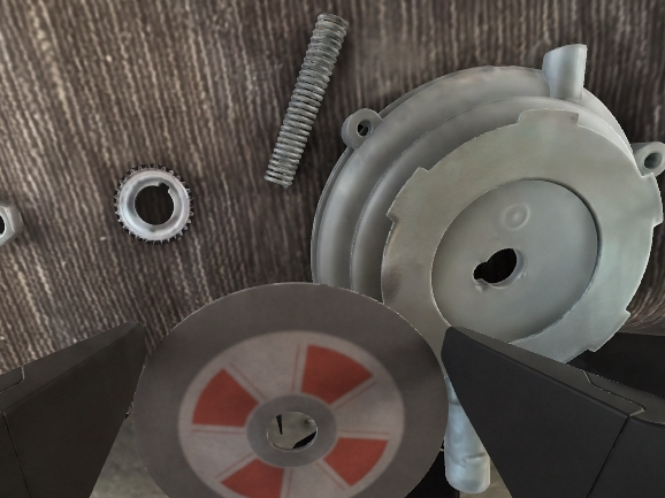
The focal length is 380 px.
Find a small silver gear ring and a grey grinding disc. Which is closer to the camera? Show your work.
Small silver gear ring: pixel (161, 216), depth ≈ 17.0 cm
Grey grinding disc: pixel (255, 350), depth ≈ 10.8 cm
Depths: 10.8 < 17.0
Closer: grey grinding disc
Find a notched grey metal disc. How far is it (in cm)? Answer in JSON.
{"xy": [564, 140], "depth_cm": 13.0}
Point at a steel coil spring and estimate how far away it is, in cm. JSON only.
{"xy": [330, 33], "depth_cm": 14.2}
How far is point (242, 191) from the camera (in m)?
0.17
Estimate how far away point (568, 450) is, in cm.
7.0
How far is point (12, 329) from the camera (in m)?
0.19
